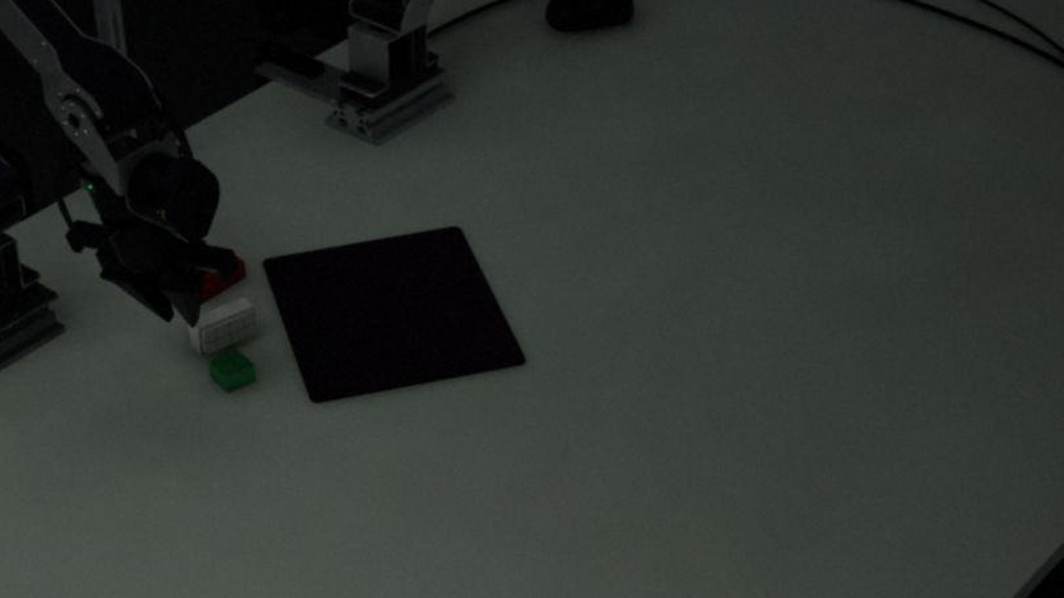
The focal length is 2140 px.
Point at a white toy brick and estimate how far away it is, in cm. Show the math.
Pixel: (234, 320)
Endpoints: (190, 340), (255, 312)
Size in the image = √((255 − 190)² + (340 − 312)²) = 71 px
True size ≈ 6.8 cm
Depth = focal length × true size / size in the image = 2140 × 6.8 / 71 = 205.0 cm
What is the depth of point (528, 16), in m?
2.585
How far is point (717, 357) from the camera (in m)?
2.022
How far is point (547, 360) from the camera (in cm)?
202.7
